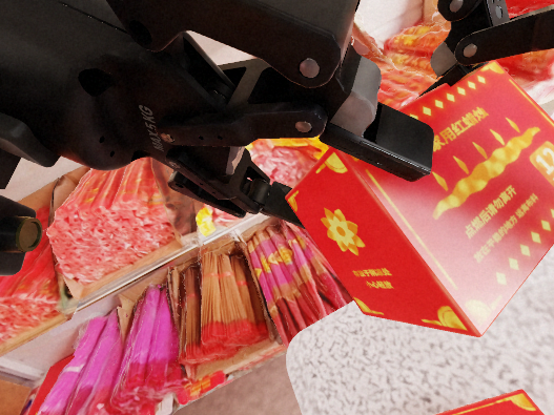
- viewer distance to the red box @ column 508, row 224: 0.10 m
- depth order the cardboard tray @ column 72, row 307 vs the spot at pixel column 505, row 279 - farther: the cardboard tray @ column 72, row 307
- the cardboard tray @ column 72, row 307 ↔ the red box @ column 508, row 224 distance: 0.77 m
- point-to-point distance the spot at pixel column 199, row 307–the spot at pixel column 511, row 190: 0.92 m
